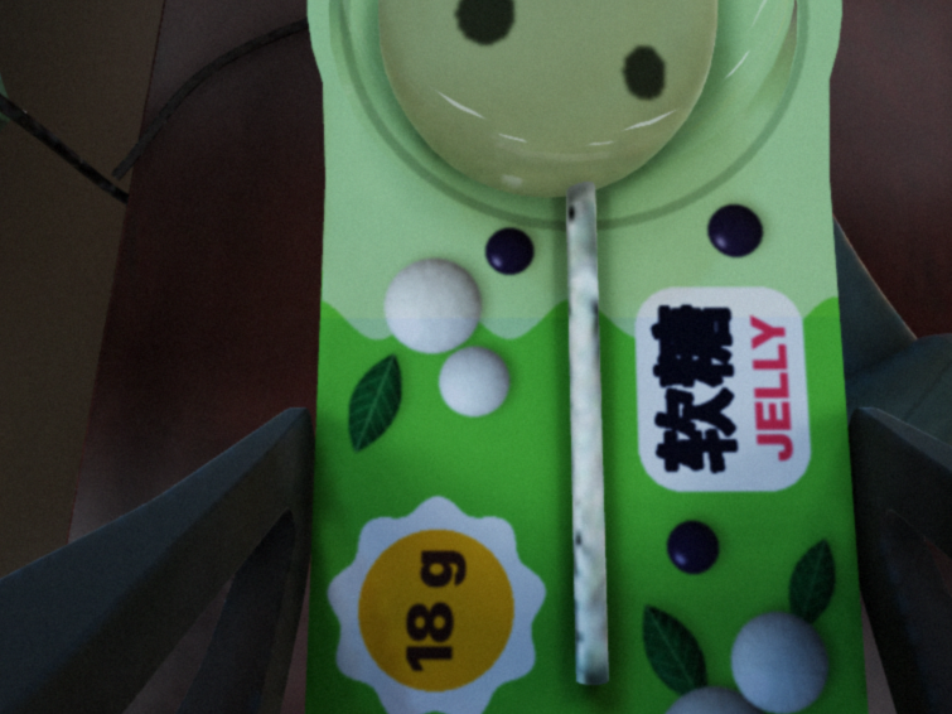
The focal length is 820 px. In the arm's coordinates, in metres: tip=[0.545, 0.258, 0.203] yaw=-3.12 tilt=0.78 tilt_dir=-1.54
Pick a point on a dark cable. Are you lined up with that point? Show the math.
Dark cable: at (34, 128)
Going straight down, the gripper lands at: (546, 476)
Gap right in the image ~ -0.146 m
Gap up in the image ~ 0.095 m
Image right, in the arm's axes = (cos(yaw), sin(yaw)) = (cos(-3.12), sin(-3.12)) = (-1.000, -0.022)
Image up, in the arm's axes = (-sin(yaw), cos(yaw)) = (0.022, -1.000)
Move = gap right * image right + gap up * image up = -0.146 * (-1.000, -0.022) + 0.095 * (0.022, -1.000) = (0.148, -0.092) m
Target = tip + move = (0.545, 0.258) + (0.148, -0.092) = (0.693, 0.166) m
Length of the move = sqrt(0.148**2 + (-0.092)**2) = 0.174 m
Lined up (within 0.02 m)? 0.174 >= 0.02, so no
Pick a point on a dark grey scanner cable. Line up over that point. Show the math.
Dark grey scanner cable: at (169, 110)
Going straight down, the gripper lands at: (546, 476)
Gap right in the image ~ -0.137 m
Gap up in the image ~ 0.132 m
Image right, in the arm's axes = (cos(yaw), sin(yaw)) = (cos(-3.12), sin(-3.12)) = (-1.000, -0.022)
Image up, in the arm's axes = (-sin(yaw), cos(yaw)) = (0.022, -1.000)
Move = gap right * image right + gap up * image up = -0.137 * (-1.000, -0.022) + 0.132 * (0.022, -1.000) = (0.140, -0.129) m
Target = tip + move = (0.545, 0.258) + (0.140, -0.129) = (0.685, 0.129) m
Length of the move = sqrt(0.140**2 + (-0.129)**2) = 0.190 m
Lined up before the move (within 0.02 m)? 0.190 >= 0.02, so no
